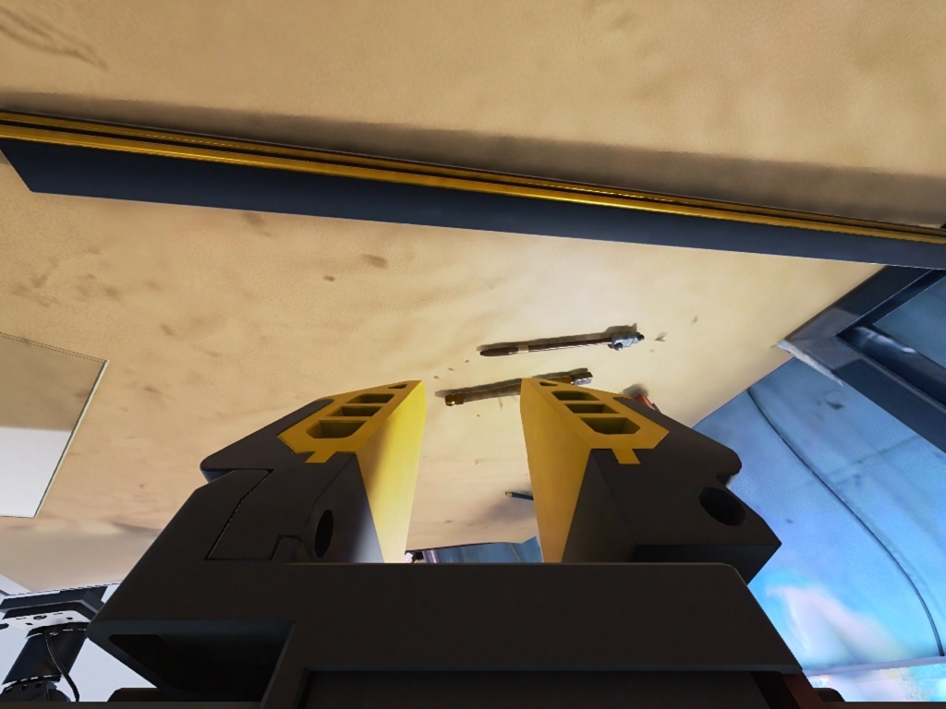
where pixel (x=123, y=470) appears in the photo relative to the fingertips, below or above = below
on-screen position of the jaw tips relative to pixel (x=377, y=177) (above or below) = below
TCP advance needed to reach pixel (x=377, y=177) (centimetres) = 7.0
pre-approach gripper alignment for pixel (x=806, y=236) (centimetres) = right 22.1, up 3.8
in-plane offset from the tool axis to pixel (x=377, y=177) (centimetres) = left 4.5, up 7.2
